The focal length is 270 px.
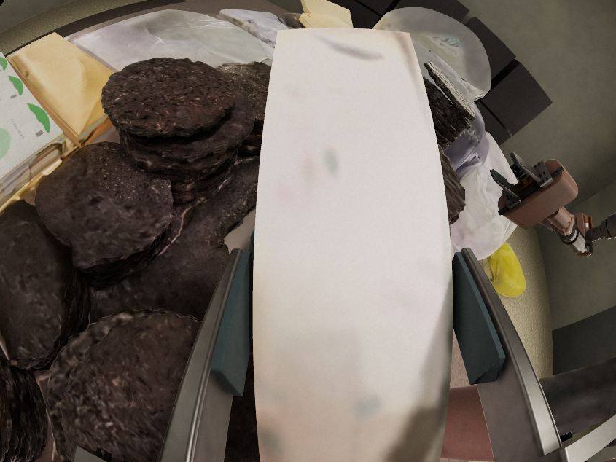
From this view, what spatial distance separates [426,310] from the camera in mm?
83

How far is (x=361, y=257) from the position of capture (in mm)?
86

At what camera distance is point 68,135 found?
13.93 inches

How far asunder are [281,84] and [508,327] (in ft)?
0.383

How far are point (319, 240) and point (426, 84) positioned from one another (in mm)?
731

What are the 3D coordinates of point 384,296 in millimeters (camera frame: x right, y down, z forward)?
(24, 21, 83)

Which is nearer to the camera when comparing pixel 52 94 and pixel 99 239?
pixel 99 239

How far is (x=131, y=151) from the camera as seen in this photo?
0.296m

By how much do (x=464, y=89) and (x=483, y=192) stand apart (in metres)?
0.875

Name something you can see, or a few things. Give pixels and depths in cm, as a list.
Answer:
- dark brown disc (170,101): 30.6 cm
- white rectangular block (319,429): 7.4 cm

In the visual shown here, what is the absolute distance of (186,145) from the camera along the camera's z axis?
319mm

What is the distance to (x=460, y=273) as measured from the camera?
0.269 feet

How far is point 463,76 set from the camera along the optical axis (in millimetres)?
1012

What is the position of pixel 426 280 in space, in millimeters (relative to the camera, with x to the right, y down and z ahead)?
(40, 17, 84)

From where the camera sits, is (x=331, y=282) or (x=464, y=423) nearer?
(x=331, y=282)

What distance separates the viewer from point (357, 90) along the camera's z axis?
0.323 feet

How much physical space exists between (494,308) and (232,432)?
18.7cm

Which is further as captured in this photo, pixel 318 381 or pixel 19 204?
pixel 19 204
